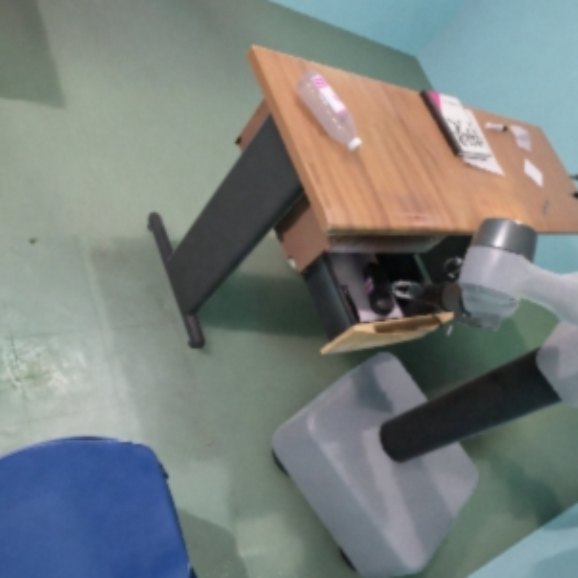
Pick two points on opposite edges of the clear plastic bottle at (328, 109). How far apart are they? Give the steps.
Actual span ~ 17.8 cm
Opposite edges: (302, 74), (352, 140)
Apparent span = sqrt((352 - 302)**2 + (140 - 74)**2) = 83 px
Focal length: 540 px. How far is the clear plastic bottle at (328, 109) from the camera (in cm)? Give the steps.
Depth = focal length * actual span / apparent span = 540 * 17.8 / 83 = 115.8 cm
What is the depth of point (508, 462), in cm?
223.3
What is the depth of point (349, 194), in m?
1.147
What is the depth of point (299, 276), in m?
2.029
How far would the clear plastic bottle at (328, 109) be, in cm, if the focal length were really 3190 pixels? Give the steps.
Depth = focal length * actual span / apparent span = 3190 * 17.8 / 83 = 684.1 cm
